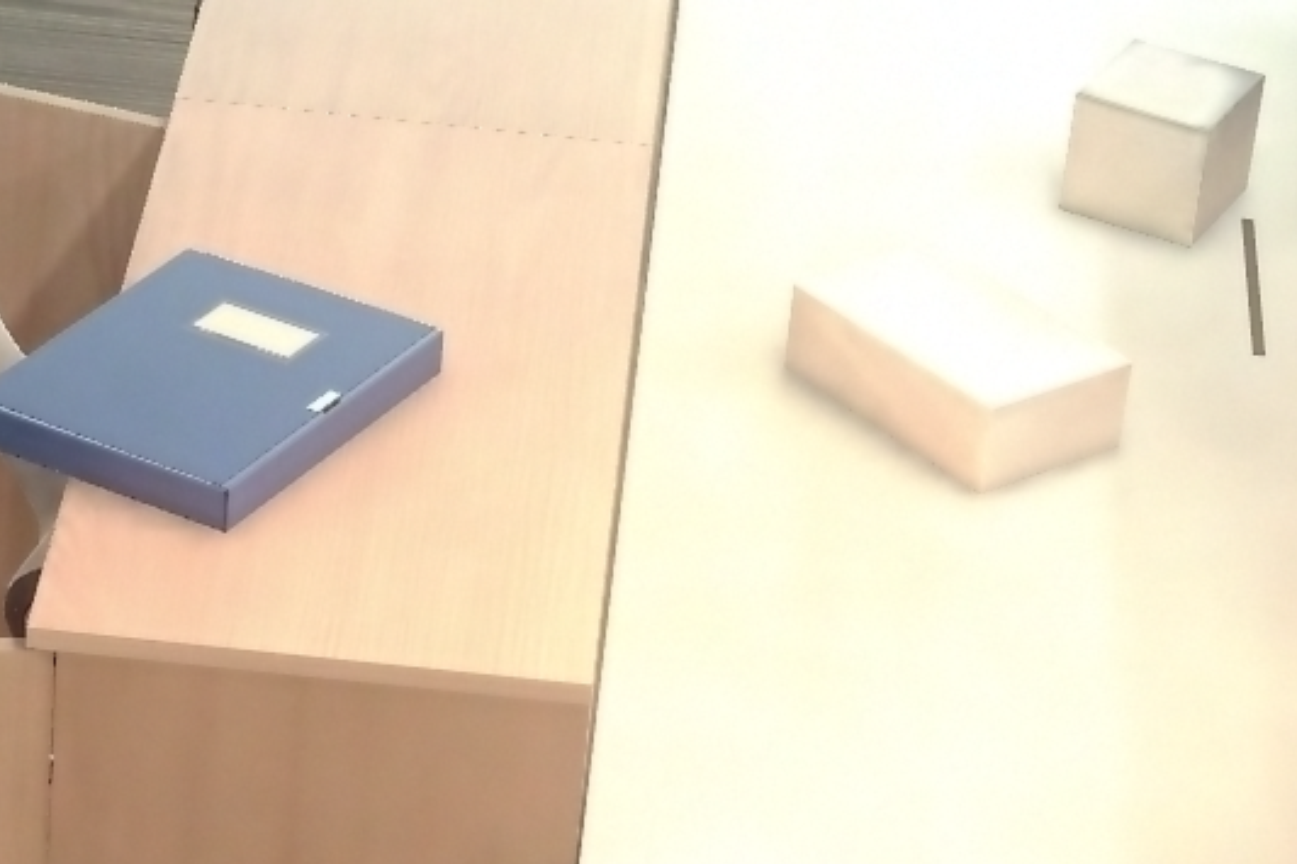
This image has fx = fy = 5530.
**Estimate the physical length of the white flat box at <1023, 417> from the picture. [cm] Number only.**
29

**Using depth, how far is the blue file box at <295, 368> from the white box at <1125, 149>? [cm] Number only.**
104

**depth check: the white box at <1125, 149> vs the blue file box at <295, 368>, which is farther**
white box

